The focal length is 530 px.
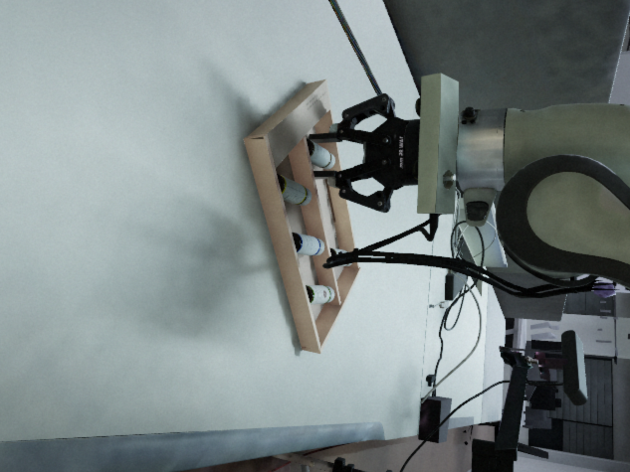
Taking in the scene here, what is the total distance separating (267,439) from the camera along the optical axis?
590 millimetres

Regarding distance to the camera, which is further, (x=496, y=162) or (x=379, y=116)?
(x=379, y=116)

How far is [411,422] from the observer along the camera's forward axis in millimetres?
1249

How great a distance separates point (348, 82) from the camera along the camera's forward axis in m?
0.808

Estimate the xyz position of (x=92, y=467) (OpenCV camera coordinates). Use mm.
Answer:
(-154, 160, 358)

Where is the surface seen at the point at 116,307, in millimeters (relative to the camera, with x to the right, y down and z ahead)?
(-141, 51, 372)

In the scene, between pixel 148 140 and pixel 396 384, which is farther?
pixel 396 384

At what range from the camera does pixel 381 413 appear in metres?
1.011

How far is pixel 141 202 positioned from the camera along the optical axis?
0.394m

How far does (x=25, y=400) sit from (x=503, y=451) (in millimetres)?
925

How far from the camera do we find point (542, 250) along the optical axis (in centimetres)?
43.7

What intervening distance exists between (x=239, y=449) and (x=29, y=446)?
26.7 cm

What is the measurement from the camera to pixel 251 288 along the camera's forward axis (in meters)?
0.547

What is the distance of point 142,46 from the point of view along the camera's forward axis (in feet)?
1.289

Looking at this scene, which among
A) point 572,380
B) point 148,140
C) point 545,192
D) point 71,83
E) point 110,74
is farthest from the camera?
point 572,380

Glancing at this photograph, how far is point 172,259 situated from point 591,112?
1.356 ft

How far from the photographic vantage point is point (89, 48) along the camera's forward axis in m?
0.346

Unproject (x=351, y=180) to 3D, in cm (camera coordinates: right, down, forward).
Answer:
(4.5, -6.9, 65.4)

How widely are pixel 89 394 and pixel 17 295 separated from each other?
0.090 m

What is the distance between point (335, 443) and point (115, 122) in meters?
0.623

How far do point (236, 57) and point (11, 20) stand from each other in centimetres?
24.4

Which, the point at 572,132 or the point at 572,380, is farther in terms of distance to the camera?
the point at 572,380

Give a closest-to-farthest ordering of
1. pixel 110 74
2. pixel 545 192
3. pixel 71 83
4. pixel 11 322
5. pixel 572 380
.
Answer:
1. pixel 11 322
2. pixel 71 83
3. pixel 110 74
4. pixel 545 192
5. pixel 572 380
